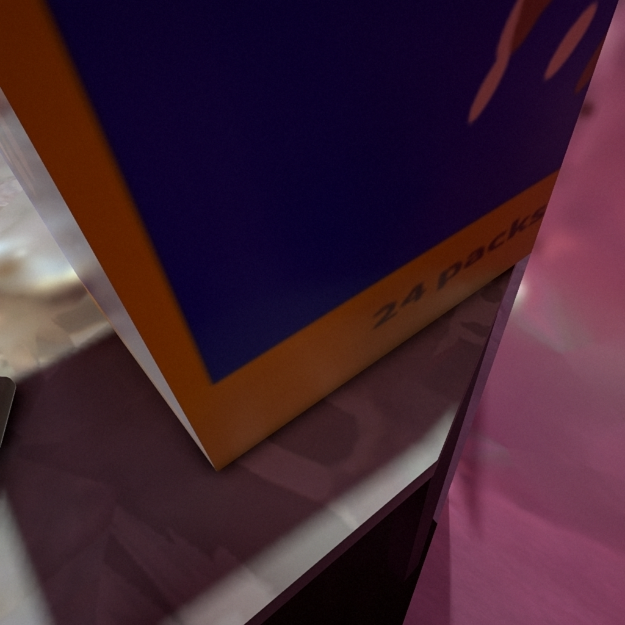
<question>The surface at (227, 291) is how far from the camera in m?</question>
<answer>0.106 meters</answer>
<question>I need to know which of the surface at (154, 75) and the surface at (185, 249) is farther from the camera.</question>
<answer>the surface at (185, 249)</answer>
<question>Checking: how far is the surface at (220, 134) from my camera right now in m?</question>
<answer>0.084 meters</answer>
<question>How far is the surface at (271, 193) from me, looking through this camera in m?</question>
<answer>0.098 meters</answer>
<question>What's the spatial distance between the surface at (220, 134) and the surface at (189, 252) in m?</question>
<answer>0.023 meters</answer>
